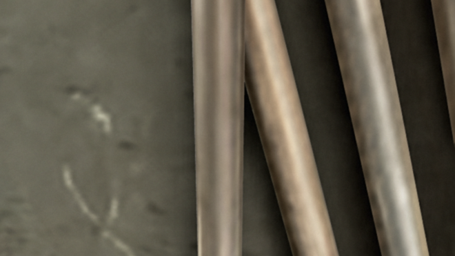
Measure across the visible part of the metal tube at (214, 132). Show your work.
True size ≈ 1.3 cm
Endpoints: (194, 132), (243, 132)
Size in pixels = 243 − 194 = 49 px
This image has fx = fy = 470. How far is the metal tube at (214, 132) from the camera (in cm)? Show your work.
Distance = focal length × true size ÷ size in pixels = 470 × 1.3 ÷ 49 = 12.5 cm
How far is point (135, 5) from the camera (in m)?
0.142
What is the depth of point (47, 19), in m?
0.148
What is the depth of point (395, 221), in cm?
12.7
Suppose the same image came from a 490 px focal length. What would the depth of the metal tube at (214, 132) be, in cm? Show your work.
Distance = focal length × true size ÷ size in pixels = 490 × 1.3 ÷ 49 = 13.0 cm
